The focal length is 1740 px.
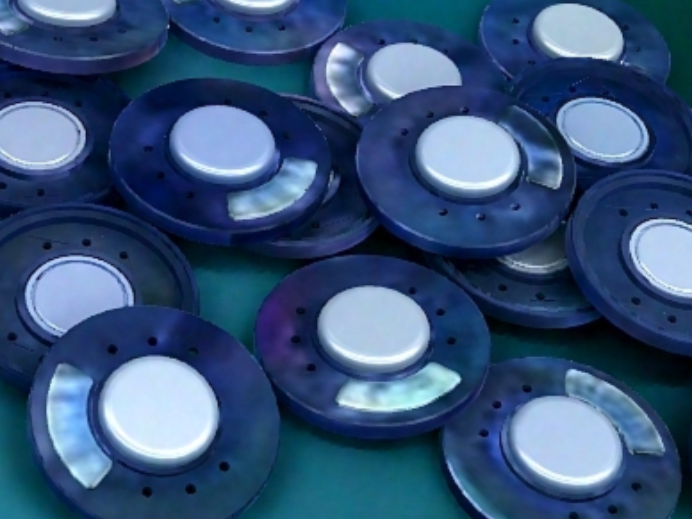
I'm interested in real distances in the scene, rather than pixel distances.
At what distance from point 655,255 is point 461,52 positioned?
0.209ft

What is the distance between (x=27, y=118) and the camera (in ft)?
0.967

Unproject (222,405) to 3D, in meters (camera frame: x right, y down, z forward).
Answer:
(-0.018, 0.022, 0.257)

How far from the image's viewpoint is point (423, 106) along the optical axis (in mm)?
303

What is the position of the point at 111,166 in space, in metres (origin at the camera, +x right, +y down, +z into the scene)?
(-0.039, -0.015, 0.285)

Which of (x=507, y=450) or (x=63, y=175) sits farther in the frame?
(x=63, y=175)

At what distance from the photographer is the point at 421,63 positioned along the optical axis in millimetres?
320

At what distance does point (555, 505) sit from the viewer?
260mm

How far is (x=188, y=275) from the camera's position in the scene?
27.4 cm

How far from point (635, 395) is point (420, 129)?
2.33 inches

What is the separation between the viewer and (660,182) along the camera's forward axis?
0.299 m

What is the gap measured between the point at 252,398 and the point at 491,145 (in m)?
0.066

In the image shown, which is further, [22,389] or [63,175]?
[63,175]

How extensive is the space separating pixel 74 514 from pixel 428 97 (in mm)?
101

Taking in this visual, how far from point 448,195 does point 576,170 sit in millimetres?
29

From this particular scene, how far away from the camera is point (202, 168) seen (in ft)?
0.928

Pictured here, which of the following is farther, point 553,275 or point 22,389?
point 553,275

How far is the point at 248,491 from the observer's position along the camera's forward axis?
9.87 inches

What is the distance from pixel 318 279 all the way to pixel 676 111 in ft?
0.262

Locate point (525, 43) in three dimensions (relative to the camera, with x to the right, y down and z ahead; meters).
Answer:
(0.034, -0.041, 0.334)

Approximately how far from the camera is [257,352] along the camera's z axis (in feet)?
0.886
